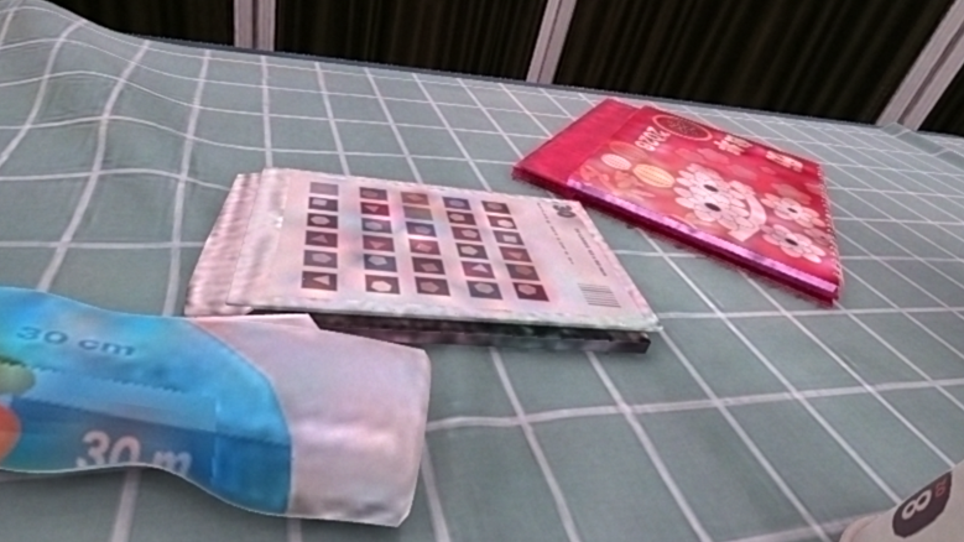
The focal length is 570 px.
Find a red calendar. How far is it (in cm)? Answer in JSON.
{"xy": [786, 240], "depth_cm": 30.8}
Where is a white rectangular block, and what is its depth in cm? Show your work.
Pixel: (272, 230)
Endpoints: (206, 240), (637, 289)
Size in the image = √((637 - 206)² + (289 - 240)²) = 434 px
True size ≈ 16.9 cm
Distance from the camera = focal length · true size / size in the image = 570 · 16.9 / 434 = 22.2 cm
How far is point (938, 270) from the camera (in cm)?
34.7
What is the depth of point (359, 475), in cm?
12.5
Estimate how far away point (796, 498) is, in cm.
17.7
